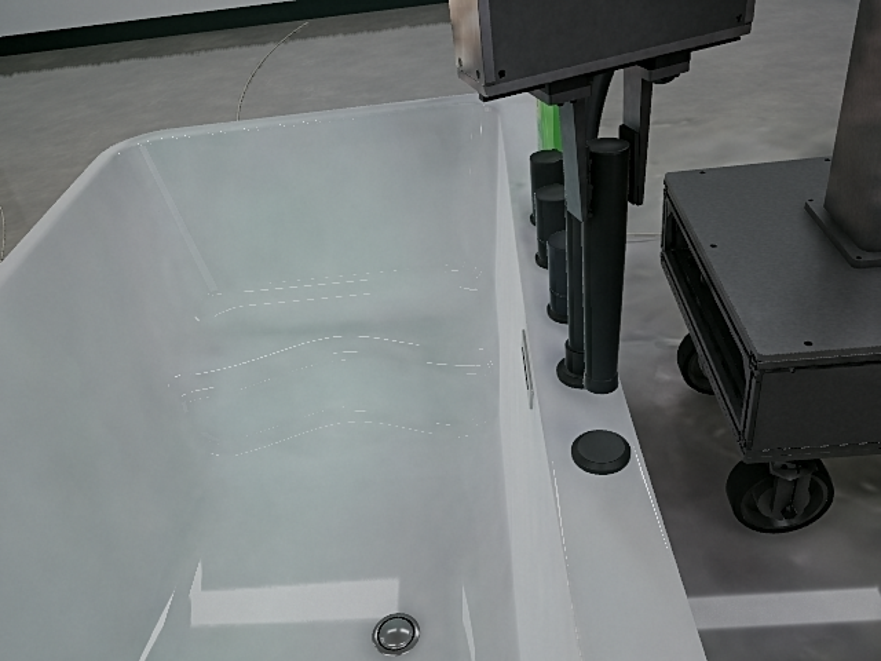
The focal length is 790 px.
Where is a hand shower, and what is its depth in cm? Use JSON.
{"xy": [614, 176], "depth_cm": 47.5}
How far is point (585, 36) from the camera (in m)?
0.414
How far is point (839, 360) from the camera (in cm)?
90.7
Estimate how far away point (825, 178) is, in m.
1.240
